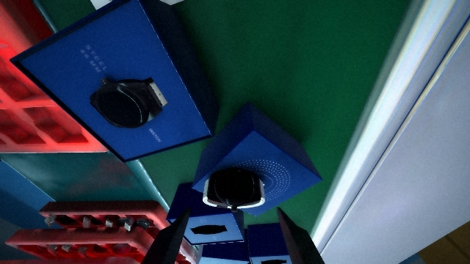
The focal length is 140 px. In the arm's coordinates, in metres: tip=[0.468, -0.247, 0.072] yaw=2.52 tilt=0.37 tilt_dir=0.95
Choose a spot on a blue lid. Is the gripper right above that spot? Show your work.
Blue lid: pixel (272, 142)
Going straight down, the gripper lands at: (233, 196)
Gap right in the picture ~ 0.041 m
Gap up in the picture ~ 0.053 m
Picture right, in the arm's axes = (cos(yaw), sin(yaw)) = (cos(2.52), sin(2.52)) = (-0.813, 0.582)
Picture up, in the arm's axes = (-sin(yaw), cos(yaw)) = (-0.582, -0.813)
Move = gap right * picture right + gap up * picture up = 0.041 * (-0.813, 0.582) + 0.053 * (-0.582, -0.813) = (-0.064, -0.019) m
Target = tip + move = (0.468, -0.247) + (-0.064, -0.019) = (0.404, -0.266) m
Length of the move = sqrt((-0.064)**2 + (-0.019)**2) = 0.067 m
Lined up (within 0.02 m)? 0.067 >= 0.02, so no
